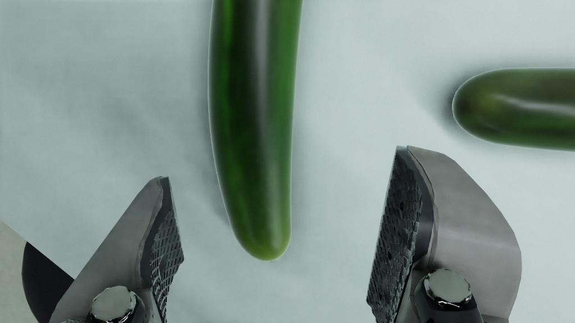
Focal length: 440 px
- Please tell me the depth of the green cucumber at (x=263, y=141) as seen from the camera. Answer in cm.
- 17.6 cm
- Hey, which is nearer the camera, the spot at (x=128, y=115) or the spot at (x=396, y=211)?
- the spot at (x=396, y=211)
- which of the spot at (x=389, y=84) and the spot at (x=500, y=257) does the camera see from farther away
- the spot at (x=389, y=84)
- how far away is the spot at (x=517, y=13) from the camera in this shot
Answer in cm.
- 17.9 cm
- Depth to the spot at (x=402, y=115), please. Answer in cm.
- 20.0 cm
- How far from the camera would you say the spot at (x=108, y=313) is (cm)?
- 7.8 cm
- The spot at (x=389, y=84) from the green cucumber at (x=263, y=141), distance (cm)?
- 6.4 cm
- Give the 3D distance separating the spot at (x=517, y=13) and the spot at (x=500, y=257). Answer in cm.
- 13.5 cm
